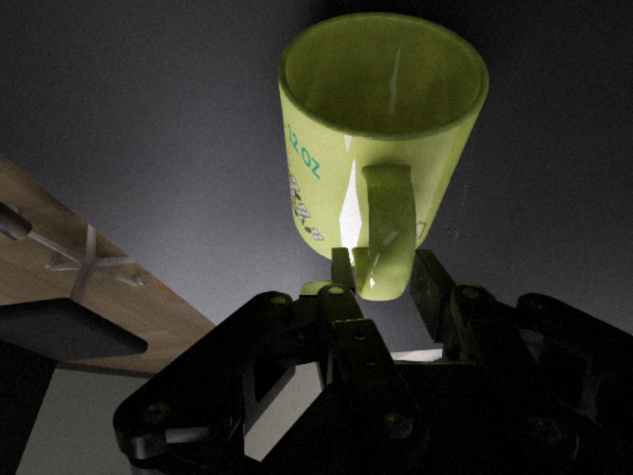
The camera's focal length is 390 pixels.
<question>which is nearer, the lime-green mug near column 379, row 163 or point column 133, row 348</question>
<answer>lime-green mug near column 379, row 163</answer>
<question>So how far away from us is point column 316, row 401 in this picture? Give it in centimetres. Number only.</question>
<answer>8.8</answer>
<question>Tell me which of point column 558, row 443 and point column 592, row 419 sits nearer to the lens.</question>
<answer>point column 558, row 443</answer>
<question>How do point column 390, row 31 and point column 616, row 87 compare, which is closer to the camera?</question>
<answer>point column 390, row 31</answer>
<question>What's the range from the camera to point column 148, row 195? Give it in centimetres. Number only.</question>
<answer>29.5</answer>
